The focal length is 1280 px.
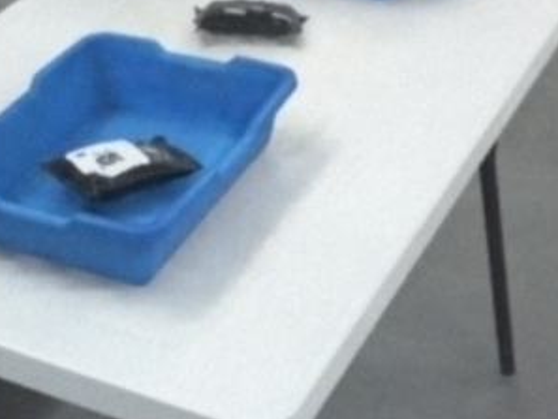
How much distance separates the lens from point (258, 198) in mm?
1217

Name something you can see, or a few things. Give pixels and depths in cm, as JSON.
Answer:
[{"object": "black packet", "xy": [134, 171], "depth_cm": 118.0}]

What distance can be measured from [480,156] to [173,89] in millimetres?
317

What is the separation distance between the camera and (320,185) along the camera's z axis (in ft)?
4.063

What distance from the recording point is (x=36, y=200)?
1204 millimetres

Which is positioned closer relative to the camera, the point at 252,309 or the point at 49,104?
the point at 252,309

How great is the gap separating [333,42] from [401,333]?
877 millimetres

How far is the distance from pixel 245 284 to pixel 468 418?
1.070 meters

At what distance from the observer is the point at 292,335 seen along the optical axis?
41.12 inches

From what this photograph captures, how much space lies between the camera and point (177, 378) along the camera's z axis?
995 millimetres

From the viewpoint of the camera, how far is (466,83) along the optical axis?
141.5 cm

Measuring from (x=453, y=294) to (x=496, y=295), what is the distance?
0.281m

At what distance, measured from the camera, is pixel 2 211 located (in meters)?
1.070

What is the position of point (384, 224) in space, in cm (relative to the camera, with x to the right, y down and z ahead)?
(9.4, 1.4, 118.3)

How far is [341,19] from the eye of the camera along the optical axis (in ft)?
5.080

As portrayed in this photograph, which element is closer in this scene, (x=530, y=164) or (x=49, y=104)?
(x=49, y=104)

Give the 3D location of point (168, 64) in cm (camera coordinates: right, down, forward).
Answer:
(-11.3, -14.7, 131.2)

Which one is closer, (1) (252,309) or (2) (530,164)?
(1) (252,309)
